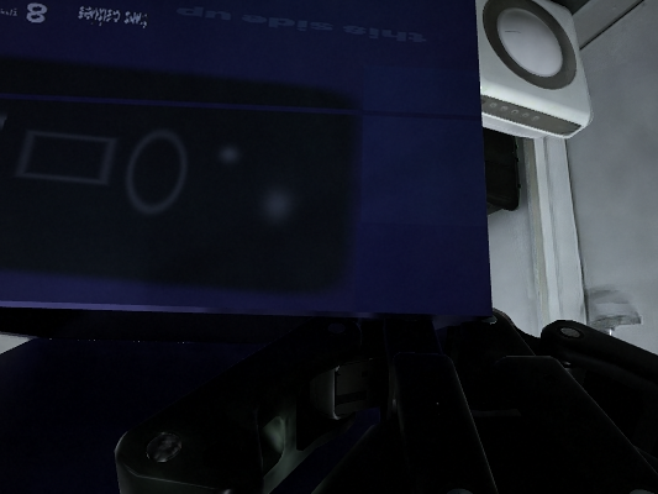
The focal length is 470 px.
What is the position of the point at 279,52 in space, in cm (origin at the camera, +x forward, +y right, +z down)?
(12.0, -1.2, -4.9)

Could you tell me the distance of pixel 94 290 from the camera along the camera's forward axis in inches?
4.06

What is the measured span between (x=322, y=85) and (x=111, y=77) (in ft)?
0.170

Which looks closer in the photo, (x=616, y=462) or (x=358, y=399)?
(x=616, y=462)

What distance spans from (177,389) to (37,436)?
0.047m

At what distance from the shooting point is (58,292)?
4.05 inches

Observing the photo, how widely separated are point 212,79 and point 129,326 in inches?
5.90

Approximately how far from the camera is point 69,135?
4.42 inches

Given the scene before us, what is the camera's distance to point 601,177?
1478 mm

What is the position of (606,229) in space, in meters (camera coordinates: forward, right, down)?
(1.428, 0.853, -0.055)

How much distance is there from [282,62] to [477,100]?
1.98 inches

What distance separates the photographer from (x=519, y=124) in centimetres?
133.6

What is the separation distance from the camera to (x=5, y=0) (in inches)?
4.77

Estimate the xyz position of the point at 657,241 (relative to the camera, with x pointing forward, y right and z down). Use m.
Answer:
(1.273, 0.901, -0.016)

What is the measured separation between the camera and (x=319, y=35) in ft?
0.399

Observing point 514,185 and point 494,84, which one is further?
point 514,185

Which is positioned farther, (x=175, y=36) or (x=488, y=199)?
(x=488, y=199)

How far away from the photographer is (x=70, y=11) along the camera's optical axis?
121 mm

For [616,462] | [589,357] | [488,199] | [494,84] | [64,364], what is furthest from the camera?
[488,199]

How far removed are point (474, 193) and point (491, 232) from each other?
1725 millimetres

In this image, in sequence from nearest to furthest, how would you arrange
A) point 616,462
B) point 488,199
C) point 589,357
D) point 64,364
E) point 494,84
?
point 616,462 → point 589,357 → point 64,364 → point 494,84 → point 488,199

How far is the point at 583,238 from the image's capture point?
1.503 meters
